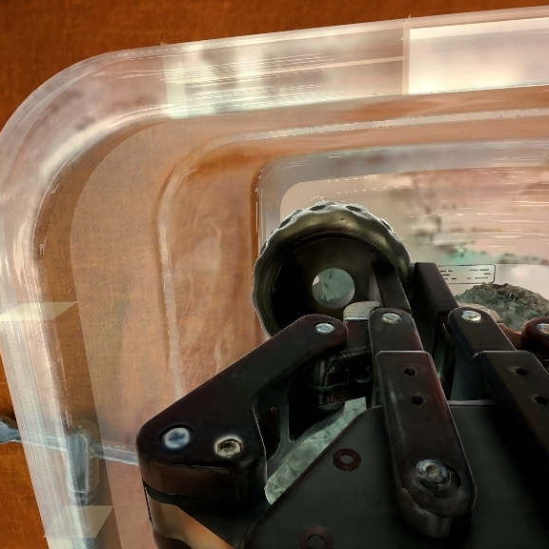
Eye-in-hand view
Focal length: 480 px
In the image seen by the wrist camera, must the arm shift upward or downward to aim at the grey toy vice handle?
Down

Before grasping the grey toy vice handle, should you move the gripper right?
No

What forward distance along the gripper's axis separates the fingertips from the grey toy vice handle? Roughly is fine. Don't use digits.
Six centimetres

